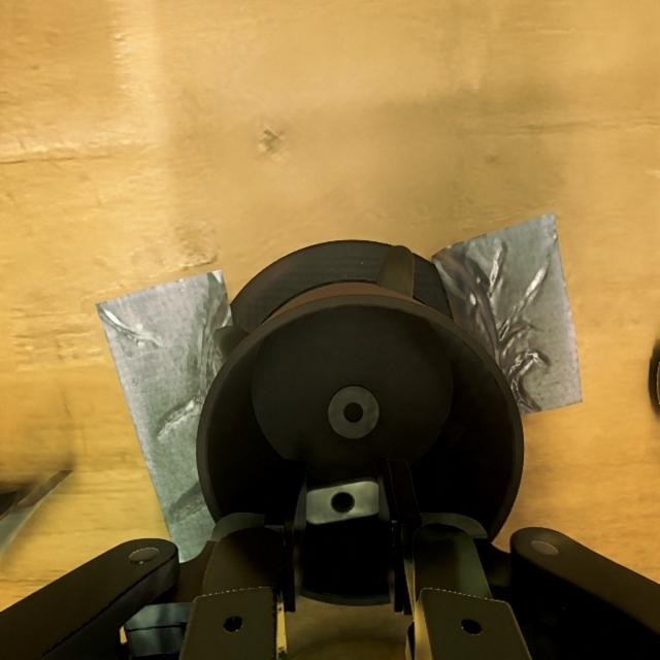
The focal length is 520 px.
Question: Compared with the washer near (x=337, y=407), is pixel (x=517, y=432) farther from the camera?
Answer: Nope.

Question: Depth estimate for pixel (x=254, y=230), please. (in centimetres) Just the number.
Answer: 18.3

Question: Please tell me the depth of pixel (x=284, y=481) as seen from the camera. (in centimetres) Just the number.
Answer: 12.5

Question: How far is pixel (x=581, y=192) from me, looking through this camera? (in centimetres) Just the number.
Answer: 18.1

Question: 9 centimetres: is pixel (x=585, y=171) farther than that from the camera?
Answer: Yep.

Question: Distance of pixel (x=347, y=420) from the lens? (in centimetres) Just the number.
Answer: 18.8

